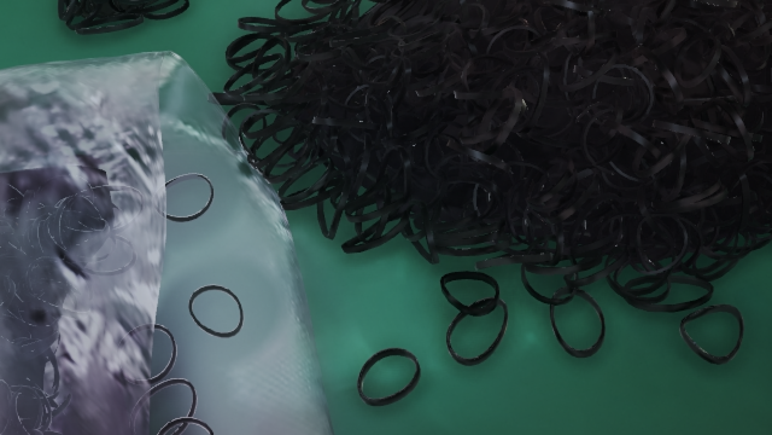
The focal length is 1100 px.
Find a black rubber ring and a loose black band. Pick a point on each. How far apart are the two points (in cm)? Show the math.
Black rubber ring: at (220, 289), depth ≈ 49.5 cm
Loose black band: at (501, 303), depth ≈ 47.6 cm
Offset across the image ≈ 12.5 cm
Depth offset = 49.5 - 47.6 = 1.9 cm
Total distance = √(offset across the image² + depth offset²) = √(12.5² + 1.9²) = 12.6 cm
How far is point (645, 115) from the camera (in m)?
0.478
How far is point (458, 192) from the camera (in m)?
0.507
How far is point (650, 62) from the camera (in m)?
0.471
